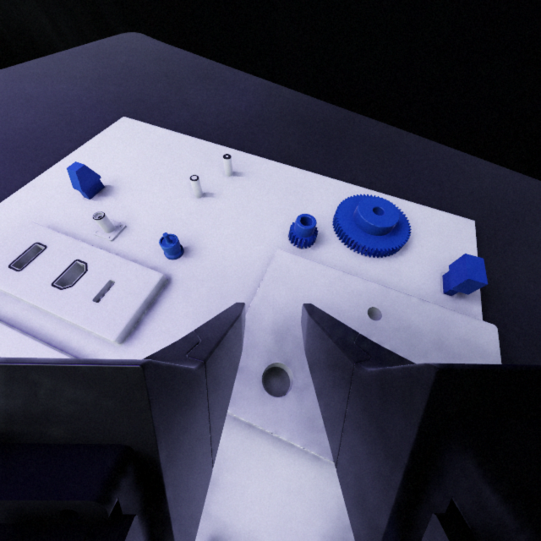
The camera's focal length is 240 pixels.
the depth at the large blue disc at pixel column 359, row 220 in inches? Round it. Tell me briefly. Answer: 7 inches.
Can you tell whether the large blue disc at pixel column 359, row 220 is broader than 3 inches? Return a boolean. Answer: false
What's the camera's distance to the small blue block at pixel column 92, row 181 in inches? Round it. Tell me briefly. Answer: Depth: 8 inches.
